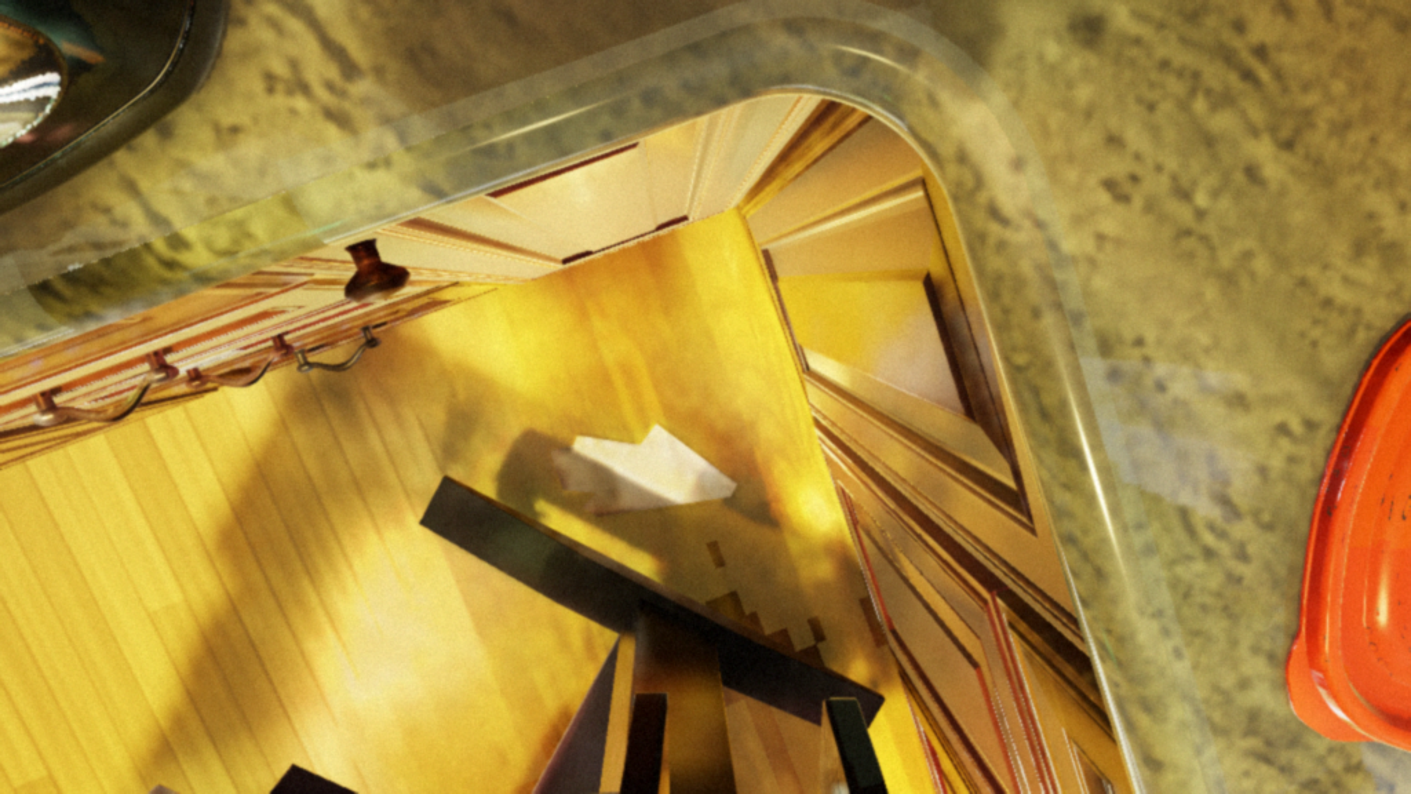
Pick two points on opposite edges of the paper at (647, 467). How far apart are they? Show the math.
Real span ≈ 20.2 cm
Edge pixels: (559, 481), (702, 459)
Span in pixels = √((702 − 559)² + (481 − 459)²) = 145 px
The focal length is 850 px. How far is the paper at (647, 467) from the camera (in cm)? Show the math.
Distance from the camera = focal length × real span / span in pixels = 850 × 20.2 / 145 = 118.4 cm
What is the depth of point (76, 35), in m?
0.191
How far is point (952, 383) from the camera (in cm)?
42.4
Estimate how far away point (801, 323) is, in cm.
87.1
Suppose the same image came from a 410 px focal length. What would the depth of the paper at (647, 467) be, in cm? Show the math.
Distance from the camera = focal length × real span / span in pixels = 410 × 20.2 / 145 = 57.1 cm
